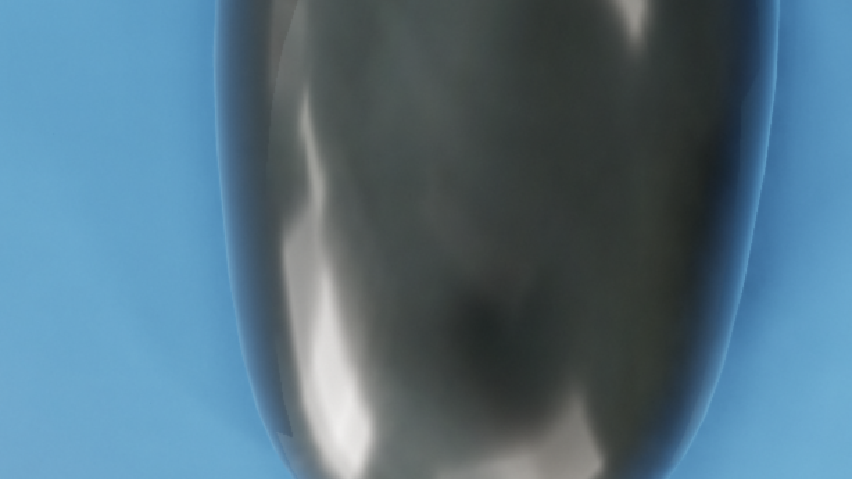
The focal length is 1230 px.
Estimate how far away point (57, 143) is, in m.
0.162
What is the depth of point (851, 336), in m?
0.166
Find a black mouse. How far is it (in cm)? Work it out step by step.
Pixel: (446, 339)
Opposite edges: (223, 215), (756, 215)
Apparent span = 756 − 223 = 533 px
Actual span ≈ 5.4 cm
Depth = focal length × actual span ÷ apparent span = 1230 × 5.4 ÷ 533 = 12.5 cm
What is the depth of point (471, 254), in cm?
11.3
